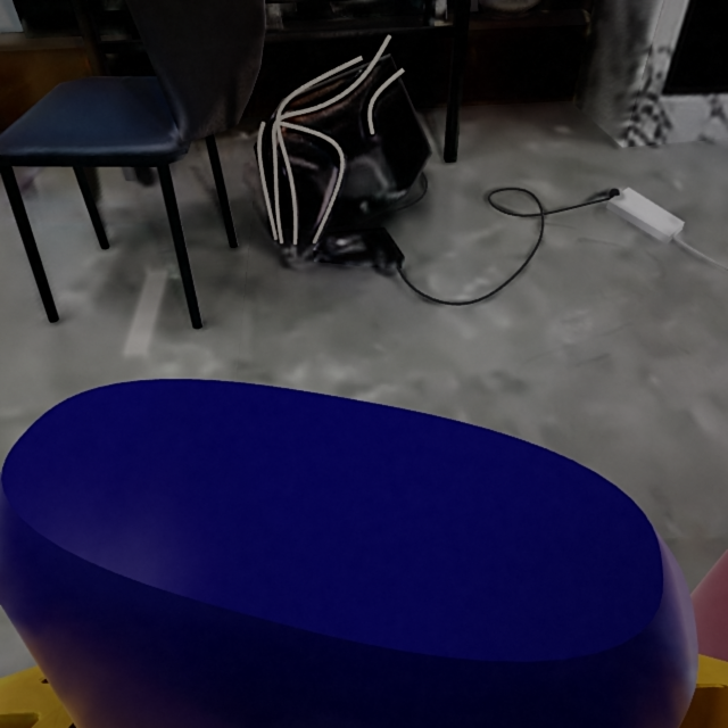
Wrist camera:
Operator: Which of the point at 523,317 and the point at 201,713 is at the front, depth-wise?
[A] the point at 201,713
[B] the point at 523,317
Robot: [A] the point at 201,713
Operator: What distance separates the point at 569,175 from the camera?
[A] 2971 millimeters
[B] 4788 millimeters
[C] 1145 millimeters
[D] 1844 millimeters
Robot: [D] 1844 millimeters
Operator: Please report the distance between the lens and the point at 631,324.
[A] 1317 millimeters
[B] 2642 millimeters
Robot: [A] 1317 millimeters
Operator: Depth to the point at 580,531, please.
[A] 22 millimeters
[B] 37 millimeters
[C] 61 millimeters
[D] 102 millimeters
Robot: [B] 37 millimeters
